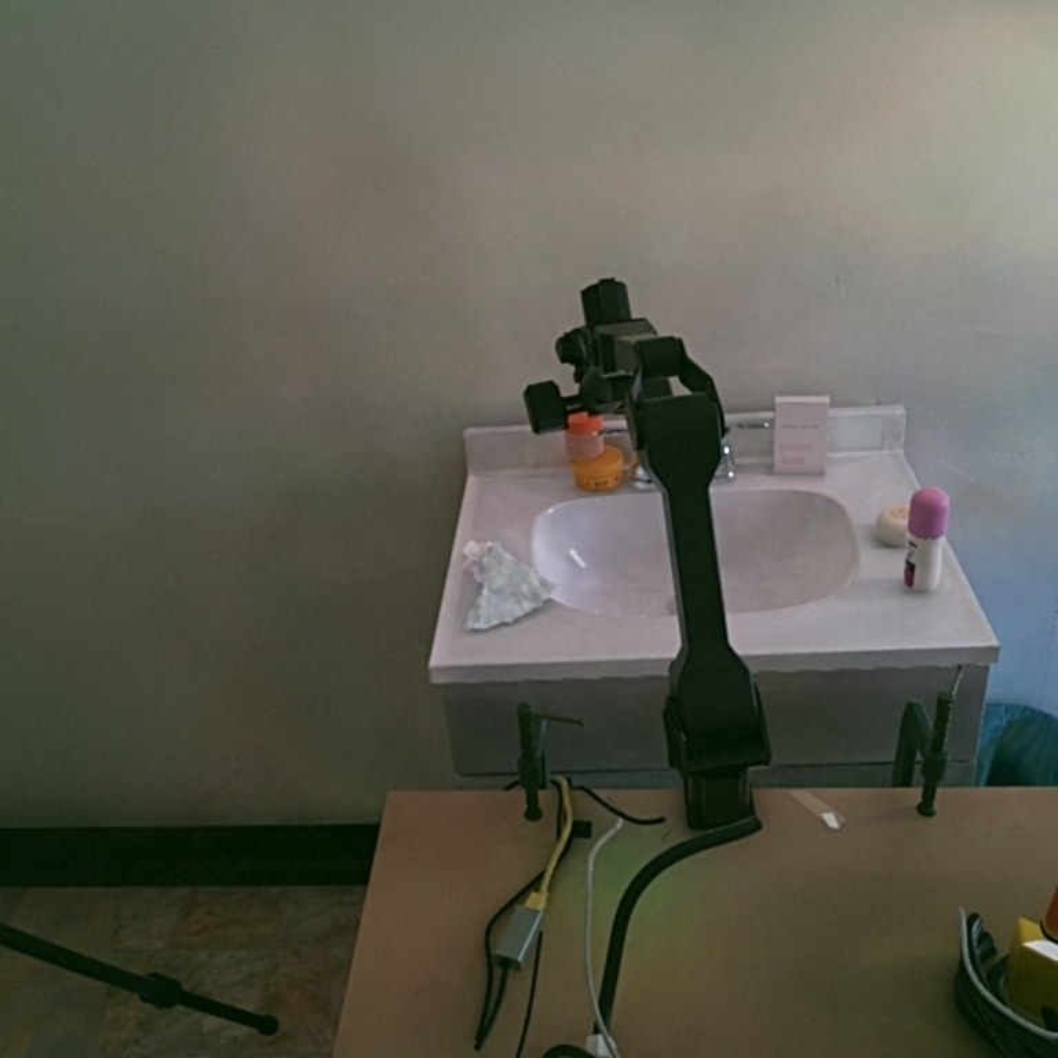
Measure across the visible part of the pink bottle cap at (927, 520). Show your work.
Actual span ~ 5.6 cm
Edges: (925, 538), (931, 487)
Span in pixels = sqrt((931 - 925)**2 + (538 - 487)**2) = 51 px
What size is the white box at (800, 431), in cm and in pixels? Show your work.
Actual span ~ 11.0 cm
Edges: (799, 474), (802, 395)
Span in pixels = sqrt((802 - 799)**2 + (474 - 395)**2) = 79 px
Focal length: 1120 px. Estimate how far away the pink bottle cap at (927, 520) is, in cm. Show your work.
Distance = focal length * actual span / span in pixels = 1120 * 5.6 / 51 = 123.0 cm
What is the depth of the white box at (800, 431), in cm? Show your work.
Distance = focal length * actual span / span in pixels = 1120 * 11.0 / 79 = 155.9 cm
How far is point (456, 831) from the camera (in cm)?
107.8
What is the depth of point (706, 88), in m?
1.348
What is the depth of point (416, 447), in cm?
162.1
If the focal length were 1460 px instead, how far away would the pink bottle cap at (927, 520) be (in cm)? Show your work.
Distance = focal length * actual span / span in pixels = 1460 * 5.6 / 51 = 160.3 cm
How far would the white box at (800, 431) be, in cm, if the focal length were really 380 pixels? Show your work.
Distance = focal length * actual span / span in pixels = 380 * 11.0 / 79 = 52.9 cm
